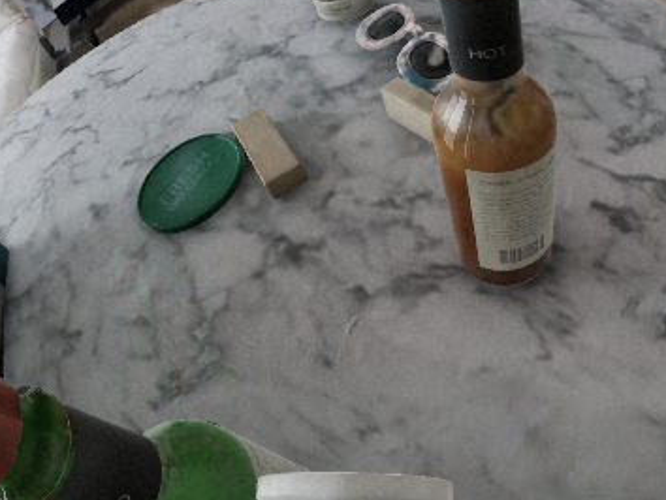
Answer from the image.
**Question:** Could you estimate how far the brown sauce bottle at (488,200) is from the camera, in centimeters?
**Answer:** Roughly 19 cm from the viewpoint.

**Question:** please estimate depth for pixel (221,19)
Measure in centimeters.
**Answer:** Looks like 50 cm.

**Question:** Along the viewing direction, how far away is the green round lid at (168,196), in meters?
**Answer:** I'd say 0.36 m.

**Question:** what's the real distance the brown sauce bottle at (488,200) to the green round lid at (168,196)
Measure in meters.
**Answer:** The distance is about 0.24 m.

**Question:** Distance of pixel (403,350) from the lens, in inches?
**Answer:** 10 in from the camera.

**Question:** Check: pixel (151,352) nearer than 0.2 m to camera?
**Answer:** no

